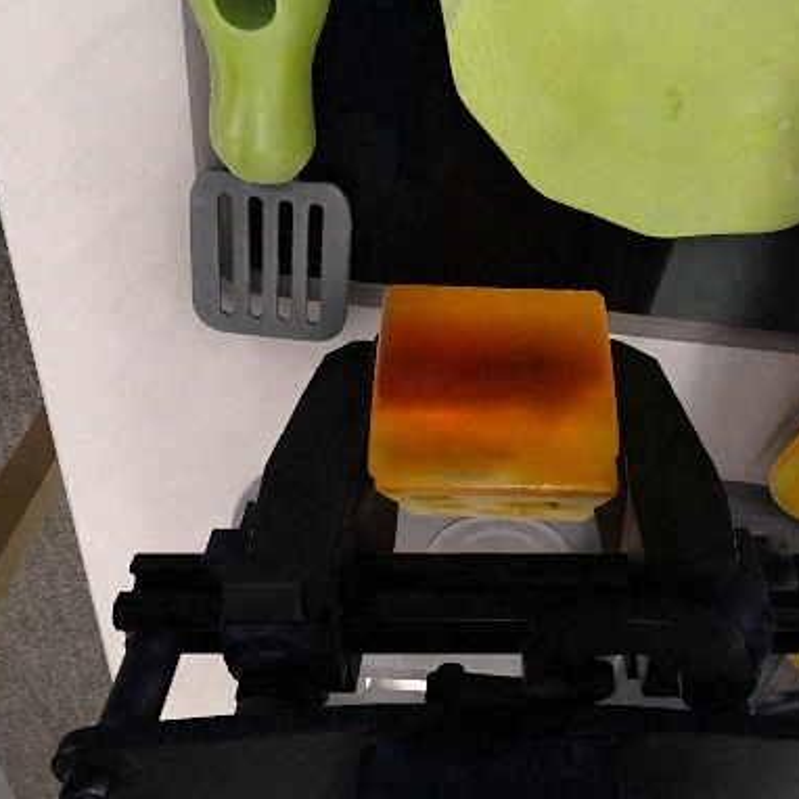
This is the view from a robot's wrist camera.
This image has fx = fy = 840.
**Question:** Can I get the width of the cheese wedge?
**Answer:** 36 millimetres, roughly.

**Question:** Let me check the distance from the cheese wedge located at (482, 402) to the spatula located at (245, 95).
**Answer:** Roughly 68 millimetres.

